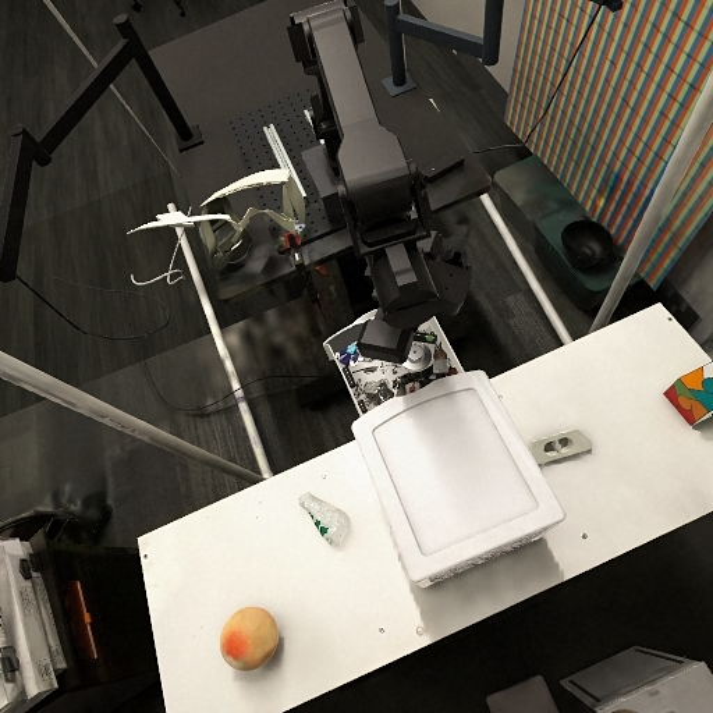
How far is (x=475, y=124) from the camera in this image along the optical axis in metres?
2.15

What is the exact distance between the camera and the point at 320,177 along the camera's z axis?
3.102ft

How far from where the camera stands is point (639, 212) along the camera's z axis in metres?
1.42

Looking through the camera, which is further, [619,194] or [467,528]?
[619,194]

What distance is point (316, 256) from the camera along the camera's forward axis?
97.2 cm

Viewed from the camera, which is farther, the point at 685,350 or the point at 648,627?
the point at 648,627

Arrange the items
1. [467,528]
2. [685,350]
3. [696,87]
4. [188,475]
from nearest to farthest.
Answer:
1. [467,528]
2. [685,350]
3. [696,87]
4. [188,475]

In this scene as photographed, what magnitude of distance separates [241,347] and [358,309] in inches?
27.02

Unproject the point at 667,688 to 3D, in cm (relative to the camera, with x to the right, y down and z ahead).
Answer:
(56.9, 60.7, 89.1)

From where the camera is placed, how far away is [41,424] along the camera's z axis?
183.4cm

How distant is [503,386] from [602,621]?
908 millimetres

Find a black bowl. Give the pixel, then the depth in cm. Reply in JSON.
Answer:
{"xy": [585, 244], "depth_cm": 156.2}

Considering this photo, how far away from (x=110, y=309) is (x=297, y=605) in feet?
5.67

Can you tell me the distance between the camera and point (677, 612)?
125.1 centimetres

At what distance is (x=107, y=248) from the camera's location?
2191 millimetres

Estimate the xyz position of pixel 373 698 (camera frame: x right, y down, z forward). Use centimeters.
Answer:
(4.6, 89.6, 127.8)

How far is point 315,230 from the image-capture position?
0.99 meters

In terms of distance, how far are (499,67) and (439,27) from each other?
1272 mm
